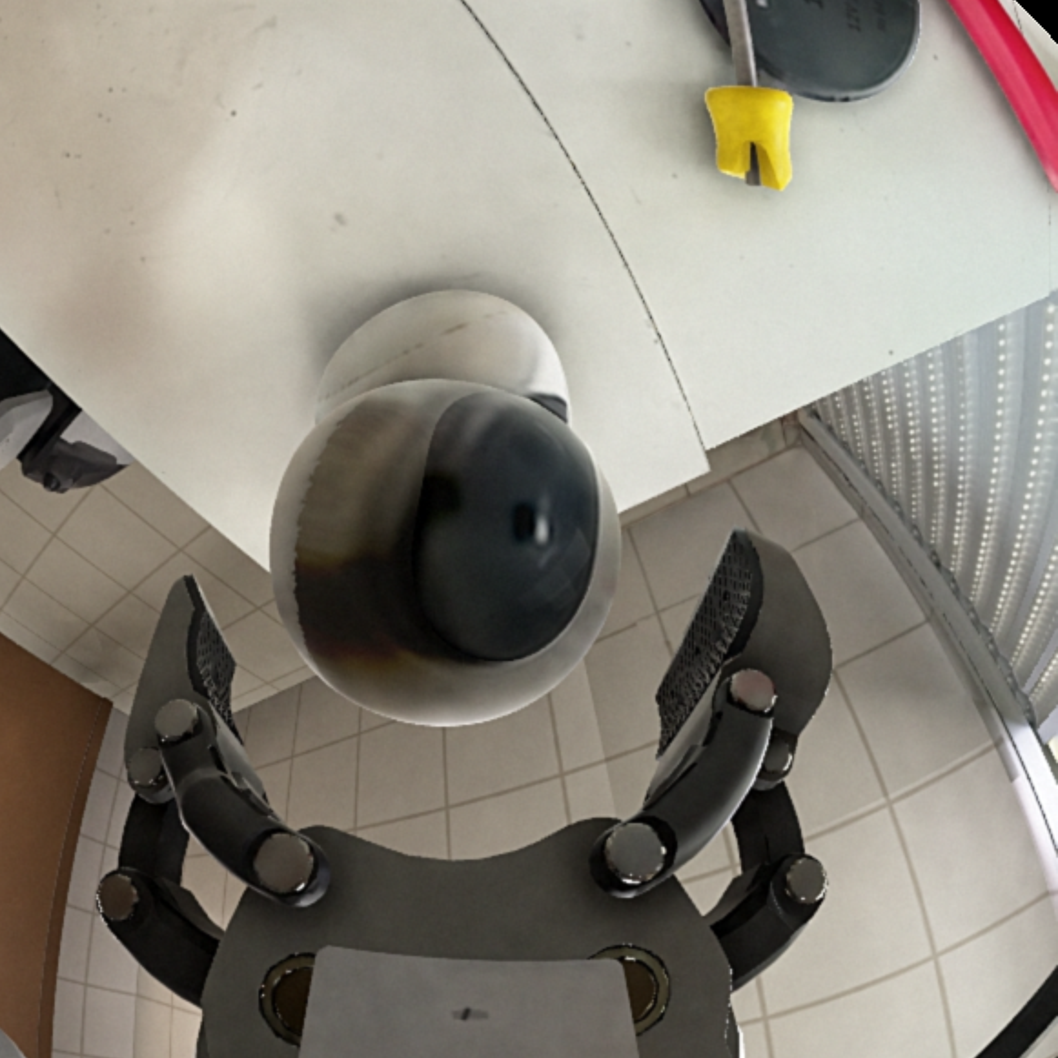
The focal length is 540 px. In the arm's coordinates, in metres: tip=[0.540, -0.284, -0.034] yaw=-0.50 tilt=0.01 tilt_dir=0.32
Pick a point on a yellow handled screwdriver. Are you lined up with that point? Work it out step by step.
Yellow handled screwdriver: at (745, 119)
Spot straight below the gripper: (452, 500)
Offset right in the picture: about 0.078 m
Offset up in the picture: about 0.103 m
Picture right, in the arm's axes = (cos(yaw), sin(yaw)) = (cos(-0.50), sin(-0.50)) = (0.878, -0.479)
Picture up, in the arm's axes = (-sin(yaw), cos(yaw)) = (0.479, 0.878)
Move = offset right * picture right + offset up * picture up = 0.078 * (0.878, -0.479) + 0.103 * (0.479, 0.878) = (0.118, 0.053) m
New position = tip + move = (0.540, -0.284) + (0.118, 0.053) = (0.658, -0.231) m
Distance to move = sqrt(0.118^2 + 0.053^2) = 0.129 m
Lined up (within 0.02 m)? 0.129 >= 0.02, so no
